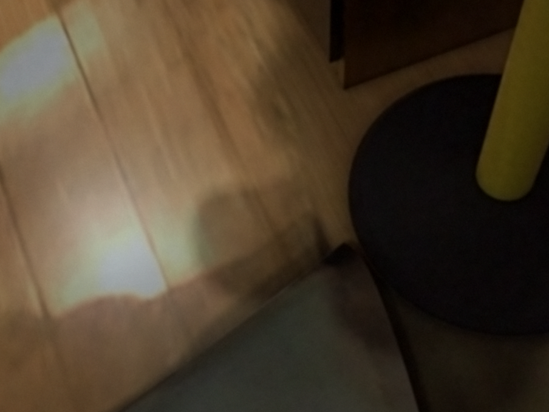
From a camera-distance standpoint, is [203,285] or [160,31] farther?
[160,31]

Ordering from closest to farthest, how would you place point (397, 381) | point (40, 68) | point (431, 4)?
point (397, 381) → point (431, 4) → point (40, 68)

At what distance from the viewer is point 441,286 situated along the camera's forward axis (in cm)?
99.4

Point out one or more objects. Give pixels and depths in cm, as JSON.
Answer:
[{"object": "barrier post", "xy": [477, 189], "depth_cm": 103.0}]

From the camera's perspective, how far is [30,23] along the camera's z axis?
1253 millimetres

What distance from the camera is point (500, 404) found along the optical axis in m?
0.961

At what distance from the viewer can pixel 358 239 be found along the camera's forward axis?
3.435ft

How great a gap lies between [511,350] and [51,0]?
2.487 ft

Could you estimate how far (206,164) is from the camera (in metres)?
1.130

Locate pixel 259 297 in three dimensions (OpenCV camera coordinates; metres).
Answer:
(-0.017, 0.102, 1.040)

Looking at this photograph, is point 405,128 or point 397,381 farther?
point 405,128

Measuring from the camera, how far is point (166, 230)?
1087 mm

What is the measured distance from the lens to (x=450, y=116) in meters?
1.095

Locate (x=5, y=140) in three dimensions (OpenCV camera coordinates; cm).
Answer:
(-33.3, -8.1, 116.0)

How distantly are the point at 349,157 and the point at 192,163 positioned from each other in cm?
19.0

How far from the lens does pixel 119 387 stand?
994 mm

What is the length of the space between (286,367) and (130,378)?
7.35 inches

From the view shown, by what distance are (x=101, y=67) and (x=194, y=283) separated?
1.110 feet
